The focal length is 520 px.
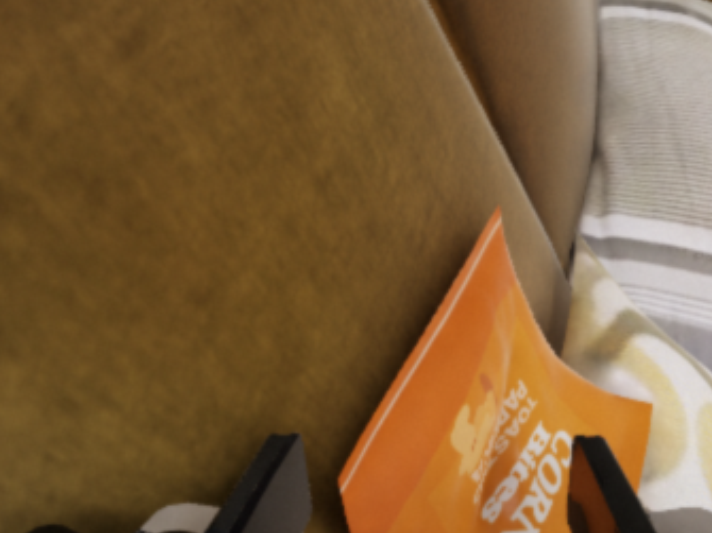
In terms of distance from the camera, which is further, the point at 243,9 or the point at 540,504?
the point at 540,504

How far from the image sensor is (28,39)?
0.07 meters

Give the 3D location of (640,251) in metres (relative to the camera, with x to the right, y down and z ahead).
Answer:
(0.252, -0.009, 0.418)

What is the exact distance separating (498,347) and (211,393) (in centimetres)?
10.7

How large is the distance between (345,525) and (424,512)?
0.03 m

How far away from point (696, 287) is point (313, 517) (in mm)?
417

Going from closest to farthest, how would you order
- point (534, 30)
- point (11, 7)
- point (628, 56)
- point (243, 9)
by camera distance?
point (11, 7) < point (243, 9) < point (534, 30) < point (628, 56)

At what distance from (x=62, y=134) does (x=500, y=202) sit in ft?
0.67

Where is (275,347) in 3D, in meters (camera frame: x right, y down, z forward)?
(-0.018, 0.018, 0.115)

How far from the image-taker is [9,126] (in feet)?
0.23

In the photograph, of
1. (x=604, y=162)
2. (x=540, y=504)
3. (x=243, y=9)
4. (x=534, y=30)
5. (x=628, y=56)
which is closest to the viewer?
(x=243, y=9)

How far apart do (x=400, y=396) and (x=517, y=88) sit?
0.730ft

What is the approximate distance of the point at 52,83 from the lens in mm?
75

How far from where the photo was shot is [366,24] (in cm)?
14.6

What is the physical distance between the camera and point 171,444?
92 mm

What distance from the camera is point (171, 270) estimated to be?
94 millimetres

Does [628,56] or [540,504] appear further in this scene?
[628,56]

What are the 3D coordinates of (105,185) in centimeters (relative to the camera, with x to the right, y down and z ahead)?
(-4.4, -1.3, 8.4)

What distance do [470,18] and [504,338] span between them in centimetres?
15.9

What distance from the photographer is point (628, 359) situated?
249mm

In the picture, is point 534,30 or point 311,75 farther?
point 534,30

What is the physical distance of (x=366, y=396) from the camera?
5.63 inches

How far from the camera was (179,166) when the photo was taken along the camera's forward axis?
96 mm
